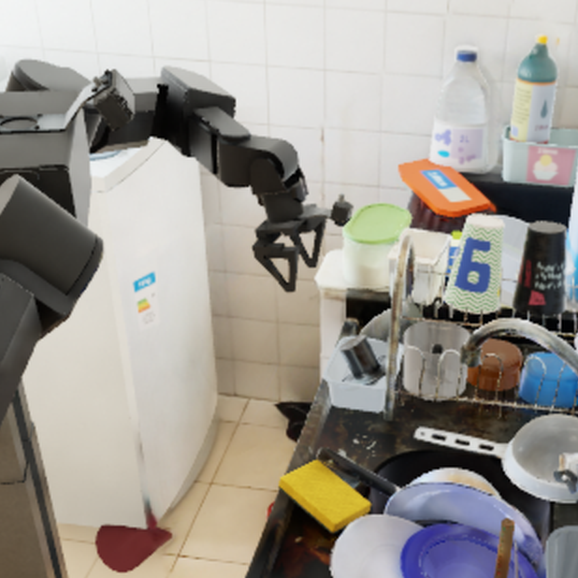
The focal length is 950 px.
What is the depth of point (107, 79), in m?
1.04
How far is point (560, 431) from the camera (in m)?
1.44
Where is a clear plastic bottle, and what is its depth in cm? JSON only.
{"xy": [466, 94], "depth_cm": 230.9}
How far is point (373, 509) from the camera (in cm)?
145.4
